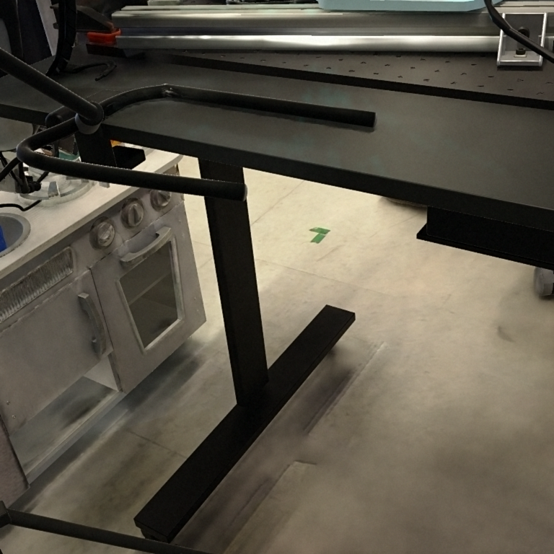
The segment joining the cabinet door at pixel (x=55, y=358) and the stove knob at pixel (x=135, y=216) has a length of 0.28m.
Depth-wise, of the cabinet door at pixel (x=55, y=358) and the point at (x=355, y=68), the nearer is the point at (x=355, y=68).
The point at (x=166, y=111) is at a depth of 0.68m.
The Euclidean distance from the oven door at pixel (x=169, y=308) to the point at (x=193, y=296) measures 0.07m.
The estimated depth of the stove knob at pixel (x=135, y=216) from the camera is 1.28m.
